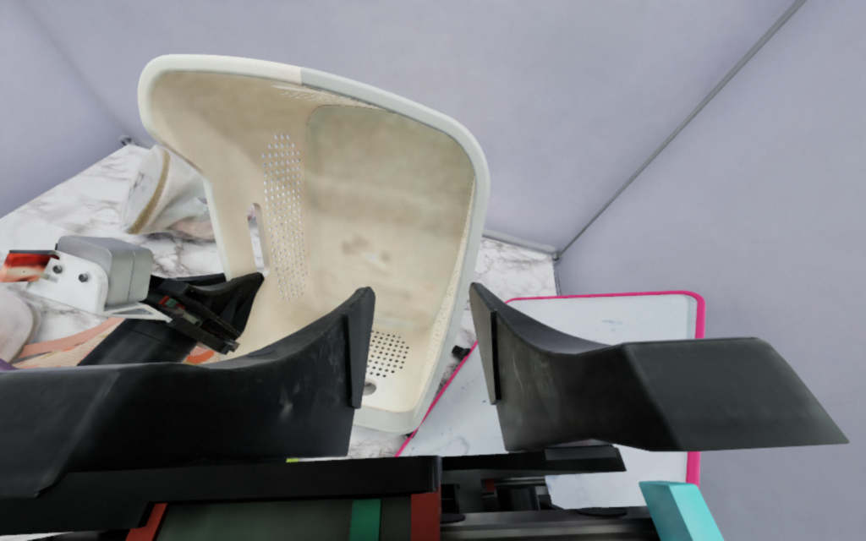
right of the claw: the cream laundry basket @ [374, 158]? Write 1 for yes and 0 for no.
0
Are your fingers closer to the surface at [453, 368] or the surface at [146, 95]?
the surface at [146, 95]
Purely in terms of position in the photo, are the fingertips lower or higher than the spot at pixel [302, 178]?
lower
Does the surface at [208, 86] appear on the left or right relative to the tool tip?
left
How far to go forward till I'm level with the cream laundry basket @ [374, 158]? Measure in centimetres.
approximately 26.4 cm
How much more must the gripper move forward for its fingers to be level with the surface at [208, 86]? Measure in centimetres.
approximately 16.5 cm
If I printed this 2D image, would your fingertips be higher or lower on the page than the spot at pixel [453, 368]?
higher
